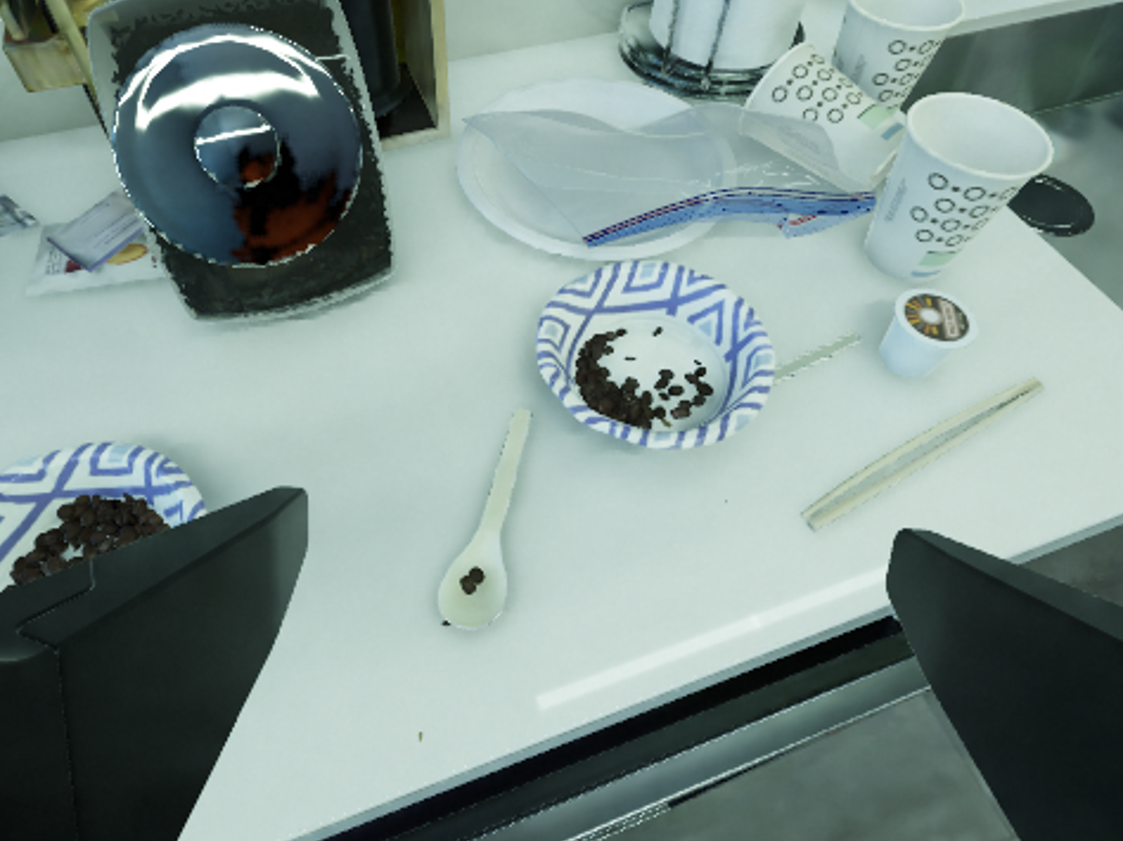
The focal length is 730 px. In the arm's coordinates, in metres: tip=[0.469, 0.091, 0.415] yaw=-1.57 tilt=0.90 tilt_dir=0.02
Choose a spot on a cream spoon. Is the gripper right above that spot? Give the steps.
Cream spoon: pixel (475, 607)
Going straight down, the gripper lands at: (521, 803)
Offset right in the picture ≈ -0.032 m
Offset up in the picture ≈ 0.084 m
Picture right, in the arm's axes = (cos(yaw), sin(yaw)) = (cos(-1.57), sin(-1.57)) = (0.001, -1.000)
Picture up, in the arm's axes = (-sin(yaw), cos(yaw)) = (1.000, 0.001)
Move = offset right × picture right + offset up × picture up = -0.032 × (0.001, -1.000) + 0.084 × (1.000, 0.001) = (0.084, 0.032) m
New position = tip + move = (0.469, 0.091) + (0.084, 0.032) = (0.553, 0.123) m
Length of the move = √(0.084² + 0.032²) = 0.090 m
Lined up (within 0.02 m)? 0.090 ≥ 0.02, so no
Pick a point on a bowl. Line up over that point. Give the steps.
Bowl: pixel (652, 294)
Going straight down, the gripper lands at: (521, 803)
Offset right in the picture ≈ 0.074 m
Offset up in the picture ≈ 0.304 m
Picture right, in the arm's axes = (cos(yaw), sin(yaw)) = (cos(-1.57), sin(-1.57)) = (0.001, -1.000)
Picture up, in the arm's axes = (-sin(yaw), cos(yaw)) = (1.000, 0.001)
Move = offset right × picture right + offset up × picture up = 0.074 × (0.001, -1.000) + 0.304 × (1.000, 0.001) = (0.304, -0.074) m
New position = tip + move = (0.469, 0.091) + (0.304, -0.074) = (0.773, 0.017) m
Length of the move = √(0.304² + (-0.074)²) = 0.313 m
Lined up before moving (within 0.02 m)? 0.313 ≥ 0.02, so no
